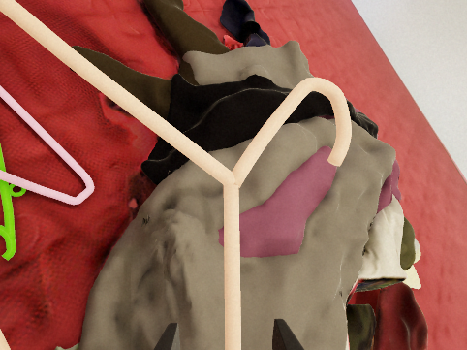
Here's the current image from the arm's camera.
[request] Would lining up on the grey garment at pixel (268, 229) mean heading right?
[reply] yes
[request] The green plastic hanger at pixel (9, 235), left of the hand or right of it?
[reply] left
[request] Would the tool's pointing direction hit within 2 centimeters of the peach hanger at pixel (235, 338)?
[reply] no
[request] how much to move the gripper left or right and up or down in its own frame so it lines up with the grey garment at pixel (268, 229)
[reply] 5.1 centimeters to the right, then 8.5 centimeters down
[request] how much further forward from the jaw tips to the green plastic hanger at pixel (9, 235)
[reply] 15.1 centimeters
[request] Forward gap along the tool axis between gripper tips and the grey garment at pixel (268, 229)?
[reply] 17.8 centimeters
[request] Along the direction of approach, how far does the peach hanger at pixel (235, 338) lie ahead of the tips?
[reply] 2.8 centimeters
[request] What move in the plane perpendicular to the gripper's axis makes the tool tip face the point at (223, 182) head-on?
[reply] 0.0 centimeters to the left, then 2.6 centimeters up
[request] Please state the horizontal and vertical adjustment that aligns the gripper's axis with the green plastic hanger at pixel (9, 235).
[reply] 20.9 centimeters to the left, then 7.2 centimeters down
